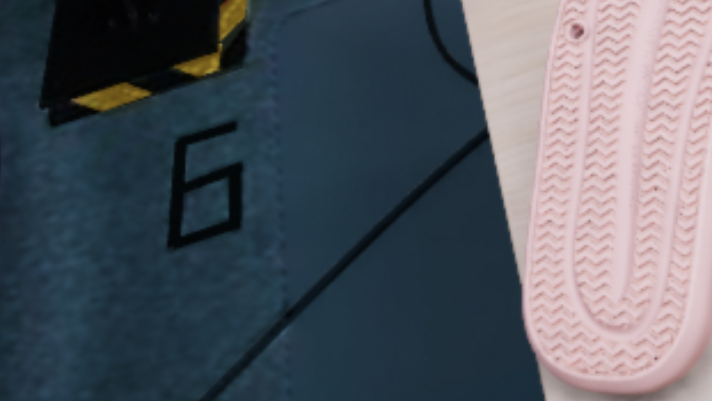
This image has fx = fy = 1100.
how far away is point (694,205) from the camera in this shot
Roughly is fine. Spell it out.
eighteen inches
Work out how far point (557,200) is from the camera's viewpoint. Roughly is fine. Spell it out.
nineteen inches
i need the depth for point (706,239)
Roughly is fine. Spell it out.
seventeen inches
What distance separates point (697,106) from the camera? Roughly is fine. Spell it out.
eighteen inches
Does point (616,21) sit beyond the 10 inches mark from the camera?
yes
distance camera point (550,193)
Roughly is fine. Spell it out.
nineteen inches
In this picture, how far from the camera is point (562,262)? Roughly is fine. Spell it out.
nineteen inches
